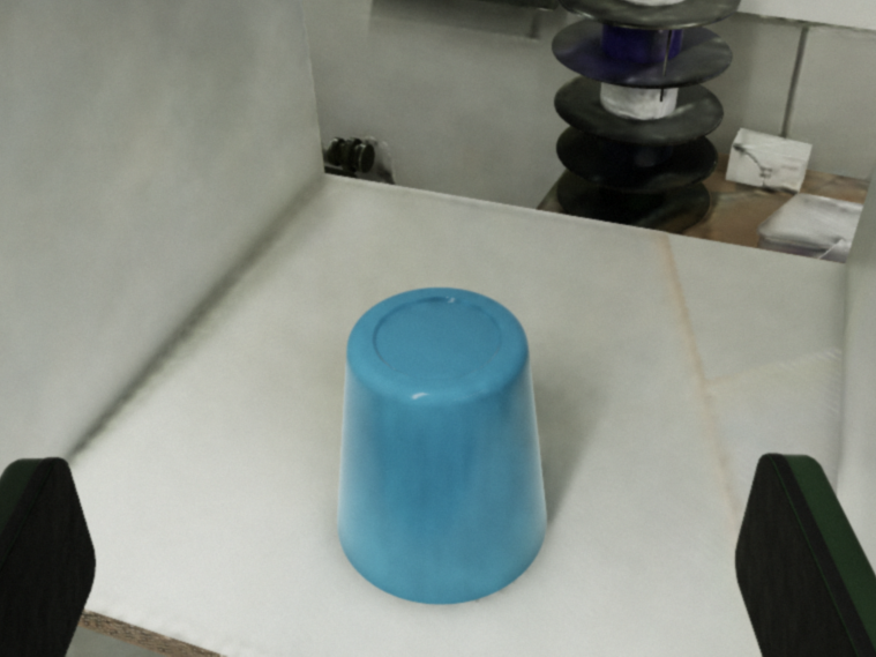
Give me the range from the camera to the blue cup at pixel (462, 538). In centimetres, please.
29.3
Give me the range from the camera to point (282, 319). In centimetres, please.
43.1
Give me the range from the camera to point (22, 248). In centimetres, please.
31.9
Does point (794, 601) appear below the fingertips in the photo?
yes
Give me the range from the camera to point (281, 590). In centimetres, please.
31.5
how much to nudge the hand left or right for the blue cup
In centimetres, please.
right 1.0
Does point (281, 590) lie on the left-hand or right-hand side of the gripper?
left
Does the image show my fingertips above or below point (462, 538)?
above
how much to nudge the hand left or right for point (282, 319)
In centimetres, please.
left 7.1
